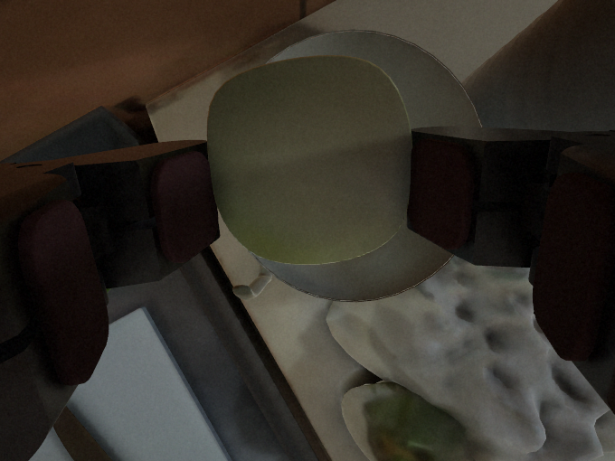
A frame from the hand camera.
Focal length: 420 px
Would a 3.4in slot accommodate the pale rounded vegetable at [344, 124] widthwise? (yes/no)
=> Yes.
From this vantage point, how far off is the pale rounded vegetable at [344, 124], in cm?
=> About 12.9cm.
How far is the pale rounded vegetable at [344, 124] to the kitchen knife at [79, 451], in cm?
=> About 41.8cm.
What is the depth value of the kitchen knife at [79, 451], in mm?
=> About 398mm.
